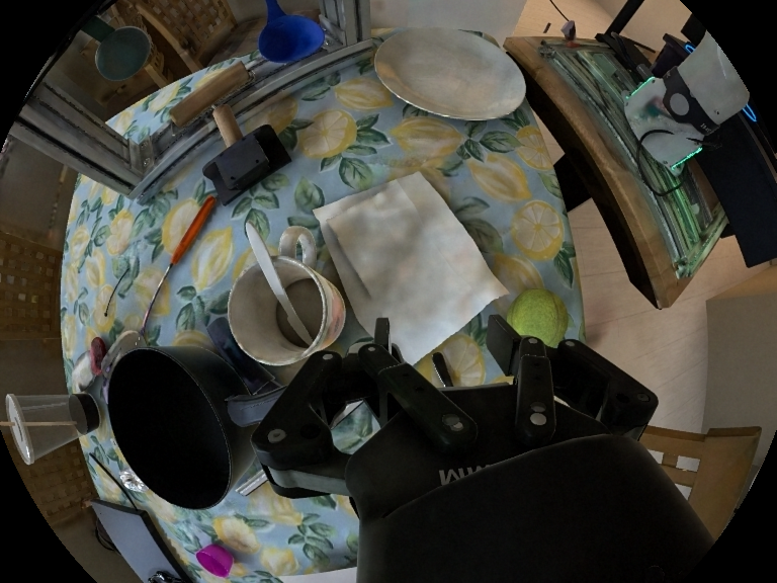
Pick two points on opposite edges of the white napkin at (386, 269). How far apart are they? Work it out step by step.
Actual size ≈ 14.3 cm
Opposite edges: (348, 298), (456, 218)
Size in pixels = √((456 − 348)² + (298 − 218)²) = 134 px
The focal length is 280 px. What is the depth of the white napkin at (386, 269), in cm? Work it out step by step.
Distance = focal length × actual size ÷ size in pixels = 280 × 14.3 ÷ 134 = 29.9 cm
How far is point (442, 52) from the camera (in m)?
0.327
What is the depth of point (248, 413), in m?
0.189
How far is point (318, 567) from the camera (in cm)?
26.2
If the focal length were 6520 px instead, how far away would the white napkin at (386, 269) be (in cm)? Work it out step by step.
Distance = focal length × actual size ÷ size in pixels = 6520 × 14.3 ÷ 134 = 695.8 cm
